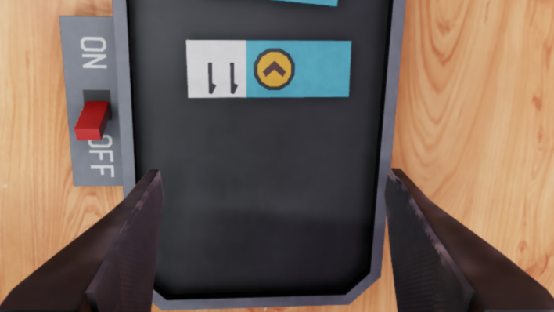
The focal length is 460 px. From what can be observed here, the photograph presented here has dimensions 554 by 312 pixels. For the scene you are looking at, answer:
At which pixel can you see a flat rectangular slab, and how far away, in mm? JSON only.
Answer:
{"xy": [250, 63], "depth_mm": 212}

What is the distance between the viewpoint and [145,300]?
0.161m

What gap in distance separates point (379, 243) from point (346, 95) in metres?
0.079

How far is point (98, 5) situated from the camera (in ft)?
0.814

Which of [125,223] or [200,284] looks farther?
[200,284]

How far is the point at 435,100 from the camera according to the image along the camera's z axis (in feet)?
0.926

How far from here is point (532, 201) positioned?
30.6 centimetres

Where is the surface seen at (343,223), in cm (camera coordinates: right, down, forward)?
(3.5, 3.5, 23.9)

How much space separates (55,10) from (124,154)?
9.8 cm

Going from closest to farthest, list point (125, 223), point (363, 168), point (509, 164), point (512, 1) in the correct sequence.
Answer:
point (125, 223) → point (363, 168) → point (512, 1) → point (509, 164)

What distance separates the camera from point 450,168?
294 mm

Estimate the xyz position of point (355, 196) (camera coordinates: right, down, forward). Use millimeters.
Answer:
(40, 21, 237)

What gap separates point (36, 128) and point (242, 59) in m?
0.134

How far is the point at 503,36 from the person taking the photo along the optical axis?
0.910 feet

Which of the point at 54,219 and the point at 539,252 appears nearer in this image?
the point at 54,219

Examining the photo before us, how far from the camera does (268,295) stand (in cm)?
23.9

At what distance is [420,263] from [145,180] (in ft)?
0.333

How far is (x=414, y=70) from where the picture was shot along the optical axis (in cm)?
27.6
